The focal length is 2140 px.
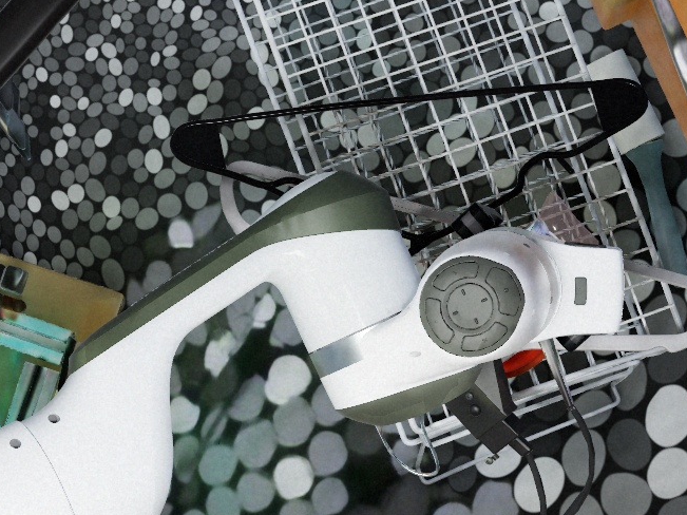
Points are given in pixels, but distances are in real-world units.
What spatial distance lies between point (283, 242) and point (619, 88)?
1.588 feet

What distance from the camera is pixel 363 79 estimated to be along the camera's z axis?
86.59 inches

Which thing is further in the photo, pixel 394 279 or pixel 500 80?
pixel 500 80

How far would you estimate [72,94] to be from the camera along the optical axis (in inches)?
87.40

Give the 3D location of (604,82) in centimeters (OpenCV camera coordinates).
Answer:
(22.6, -15.2, 186.4)

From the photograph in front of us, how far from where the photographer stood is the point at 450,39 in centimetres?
220.8

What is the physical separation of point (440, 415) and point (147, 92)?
447mm

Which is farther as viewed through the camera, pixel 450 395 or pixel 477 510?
pixel 477 510

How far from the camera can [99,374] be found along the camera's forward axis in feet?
4.723

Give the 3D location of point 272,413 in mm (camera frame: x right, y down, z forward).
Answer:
(-71, 157, 2163)

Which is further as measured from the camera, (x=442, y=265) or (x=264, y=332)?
(x=264, y=332)

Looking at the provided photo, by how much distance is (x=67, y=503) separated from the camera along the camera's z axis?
4.585ft

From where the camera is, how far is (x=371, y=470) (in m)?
2.167

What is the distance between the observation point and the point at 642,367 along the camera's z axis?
2199 mm

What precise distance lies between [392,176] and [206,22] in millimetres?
442

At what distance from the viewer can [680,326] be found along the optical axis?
1849 mm

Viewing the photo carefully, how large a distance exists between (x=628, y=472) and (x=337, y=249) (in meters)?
0.772
